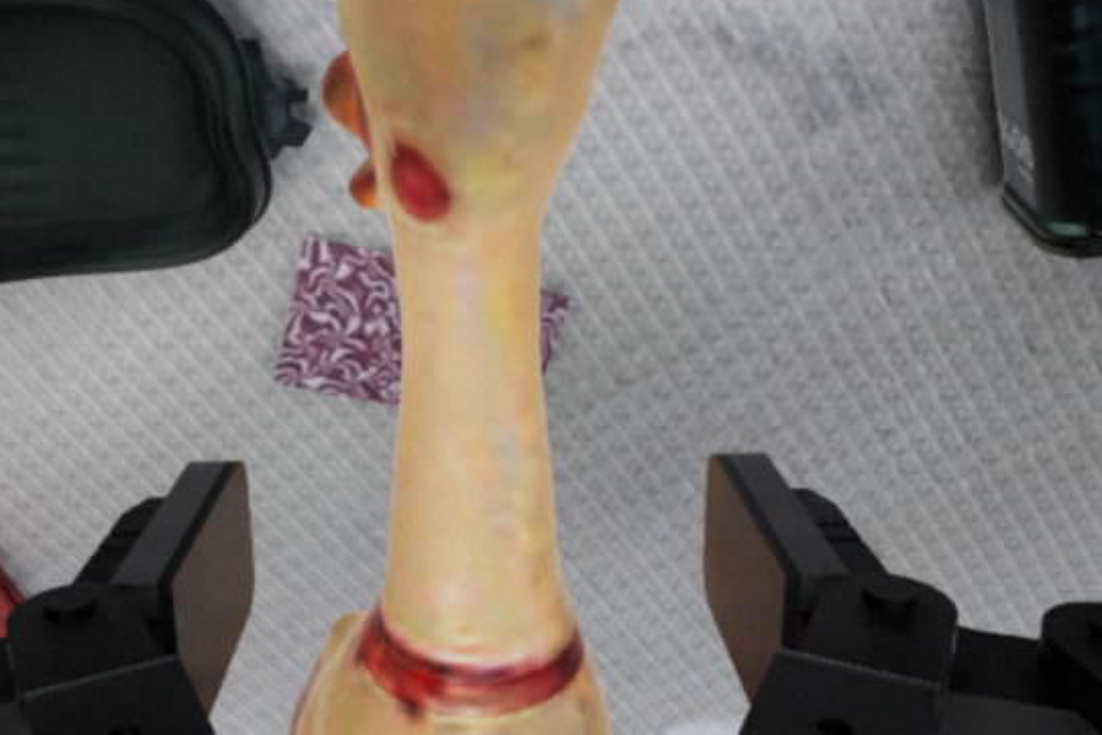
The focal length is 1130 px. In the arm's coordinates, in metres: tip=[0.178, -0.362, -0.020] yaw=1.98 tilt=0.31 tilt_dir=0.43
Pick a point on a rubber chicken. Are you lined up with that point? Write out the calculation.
Rubber chicken: pixel (502, 654)
Spot straight below the gripper: (473, 347)
Gap right in the picture ≈ 0.004 m
Gap up in the picture ≈ -0.065 m
Picture right, in the arm's axes = (cos(yaw), sin(yaw)) = (cos(1.98), sin(1.98)) = (-0.398, 0.917)
Picture up, in the arm's axes = (-sin(yaw), cos(yaw)) = (-0.917, -0.398)
Move = gap right * picture right + gap up * picture up = 0.004 * (-0.398, 0.917) + (-0.065) * (-0.917, -0.398) = (0.058, 0.030) m
Target = tip + move = (0.178, -0.362) + (0.058, 0.030) = (0.236, -0.332) m
Distance to move = sqrt(0.058^2 + 0.030^2) = 0.065 m
Lined up (within 0.02 m)? 0.065 >= 0.02, so no
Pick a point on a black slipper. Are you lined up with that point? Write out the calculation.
Black slipper: pixel (74, 141)
Spot straight below the gripper: (473, 347)
Gap right in the picture ≈ -0.112 m
Gap up in the picture ≈ -0.021 m (as if seen from straight overhead; perspective puts the point's pixel above the landing spot)
Picture right, in the arm's axes = (cos(yaw), sin(yaw)) = (cos(1.98), sin(1.98)) = (-0.398, 0.917)
Picture up, in the arm's axes = (-sin(yaw), cos(yaw)) = (-0.917, -0.398)
Move = gap right * picture right + gap up * picture up = -0.112 * (-0.398, 0.917) + (-0.021) * (-0.917, -0.398) = (0.064, -0.094) m
Target = tip + move = (0.178, -0.362) + (0.064, -0.094) = (0.242, -0.456) m
Distance to move = sqrt(0.064^2 + (-0.094)^2) = 0.114 m
Lined up (within 0.02 m)? 0.114 >= 0.02, so no
